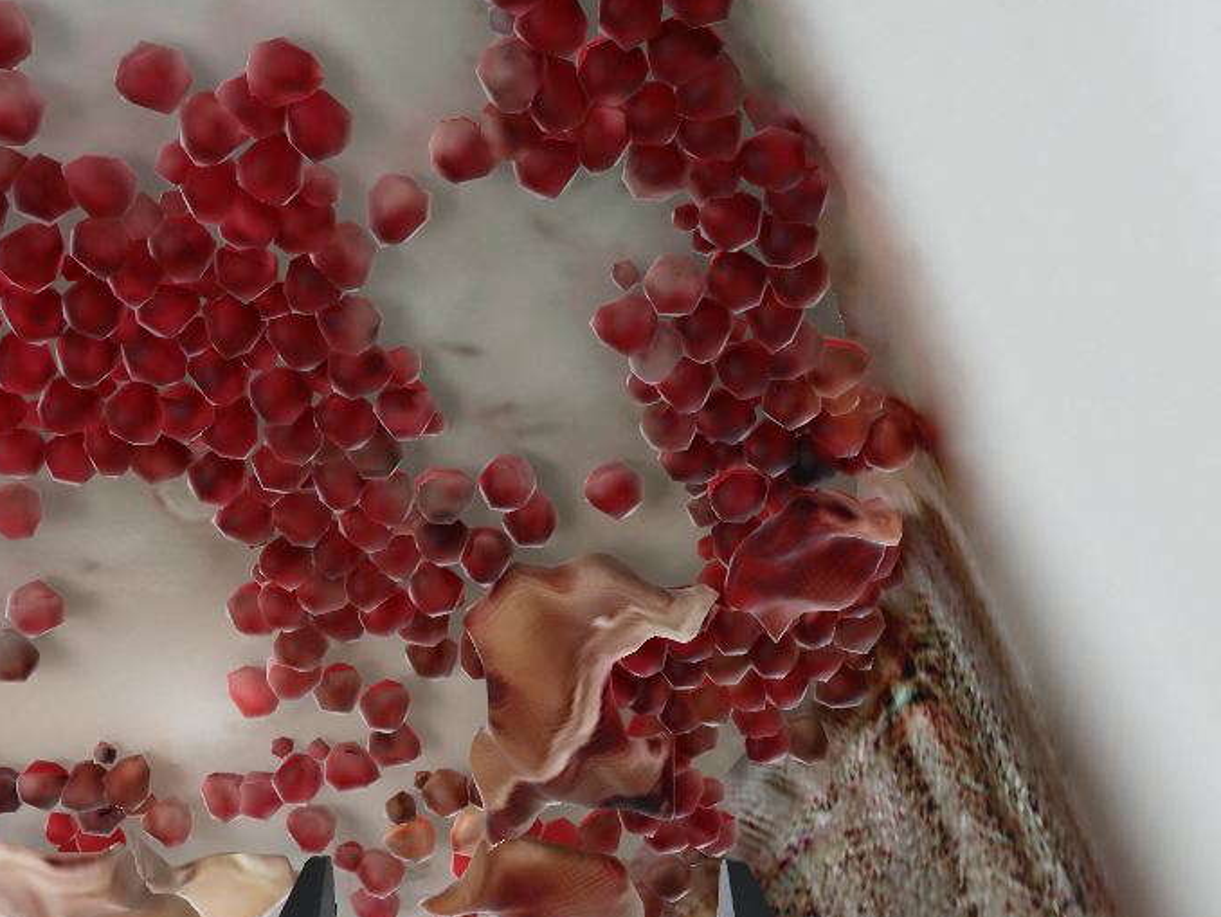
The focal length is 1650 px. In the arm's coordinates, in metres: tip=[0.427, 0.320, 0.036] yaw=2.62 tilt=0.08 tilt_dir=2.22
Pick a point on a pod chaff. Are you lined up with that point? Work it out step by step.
Pod chaff: at (566, 694)
Spot straight below the gripper: (516, 716)
Gap right in the picture ≈ 0.005 m
Gap up in the picture ≈ 0.002 m
Picture right, in the arm's axes = (cos(yaw), sin(yaw)) = (cos(2.62), sin(2.62)) = (-0.867, 0.498)
Picture up, in the arm's axes = (-sin(yaw), cos(yaw)) = (-0.498, -0.867)
Move = gap right × picture right + gap up × picture up = 0.005 × (-0.867, 0.498) + 0.002 × (-0.498, -0.867) = (-0.005, 0.001) m
Target = tip + move = (0.427, 0.320) + (-0.005, 0.001) = (0.422, 0.321) m
Length of the move = √((-0.005)² + 0.001²) = 0.005 m
Lined up (within 0.02 m)? 0.005 < 0.02, so yes
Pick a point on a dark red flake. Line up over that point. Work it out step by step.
Dark red flake: at (811, 552)
Spot straight below the gripper: (516, 716)
Gap right in the picture ≈ 0.025 m
Gap up in the picture ≈ 0.015 m
Picture right, in the arm's axes = (cos(yaw), sin(yaw)) = (cos(2.62), sin(2.62)) = (-0.867, 0.498)
Picture up, in the arm's axes = (-sin(yaw), cos(yaw)) = (-0.498, -0.867)
Move = gap right × picture right + gap up × picture up = 0.025 × (-0.867, 0.498) + 0.015 × (-0.498, -0.867) = (-0.029, -0.001) m
Target = tip + move = (0.427, 0.320) + (-0.029, -0.001) = (0.398, 0.319) m
Length of the move = √((-0.029)² + (-0.001)²) = 0.029 m
Lined up to begin with (within 0.02 m)? 0.029 ≥ 0.02, so no
